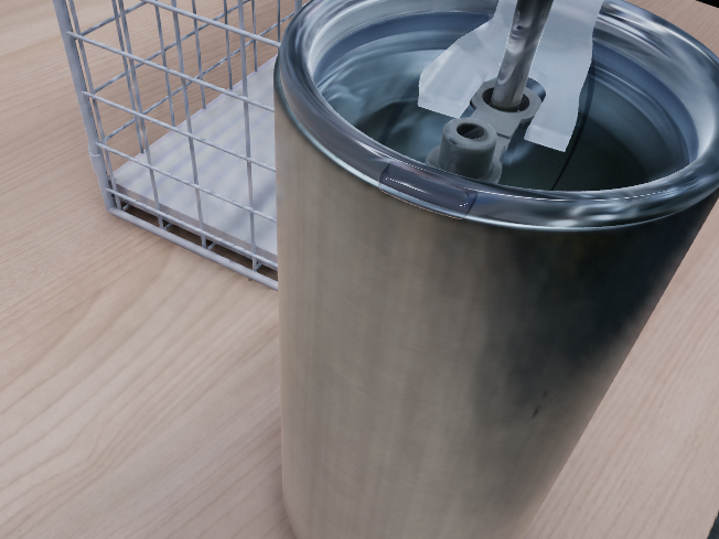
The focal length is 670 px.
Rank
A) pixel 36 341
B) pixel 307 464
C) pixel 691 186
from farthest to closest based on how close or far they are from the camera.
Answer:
pixel 36 341 → pixel 307 464 → pixel 691 186

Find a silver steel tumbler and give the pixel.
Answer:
(431, 346)

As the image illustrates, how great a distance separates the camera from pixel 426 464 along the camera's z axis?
0.146 metres

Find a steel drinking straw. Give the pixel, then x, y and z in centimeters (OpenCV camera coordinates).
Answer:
(521, 51), at (2.9, -4.0, 12.1)

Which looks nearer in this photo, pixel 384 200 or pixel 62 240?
pixel 384 200

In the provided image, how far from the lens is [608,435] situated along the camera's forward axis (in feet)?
0.856

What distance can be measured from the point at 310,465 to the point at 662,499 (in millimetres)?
144

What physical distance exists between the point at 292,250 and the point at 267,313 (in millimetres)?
163

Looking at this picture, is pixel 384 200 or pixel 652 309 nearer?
pixel 384 200

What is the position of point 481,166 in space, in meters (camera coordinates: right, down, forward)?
(0.020, -0.017, 0.109)

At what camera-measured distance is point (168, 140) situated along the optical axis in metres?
0.347

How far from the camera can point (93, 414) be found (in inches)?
9.88

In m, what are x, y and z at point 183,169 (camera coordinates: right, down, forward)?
(-0.087, -0.049, 0.331)

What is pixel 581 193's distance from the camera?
0.096 metres

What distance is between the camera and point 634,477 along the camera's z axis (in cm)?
24.9

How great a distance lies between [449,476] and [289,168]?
0.254 ft

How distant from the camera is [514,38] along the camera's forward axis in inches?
4.75

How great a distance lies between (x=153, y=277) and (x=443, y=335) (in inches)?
8.43

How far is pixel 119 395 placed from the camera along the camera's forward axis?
25.8cm

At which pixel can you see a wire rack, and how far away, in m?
[64, 21], 0.259 m
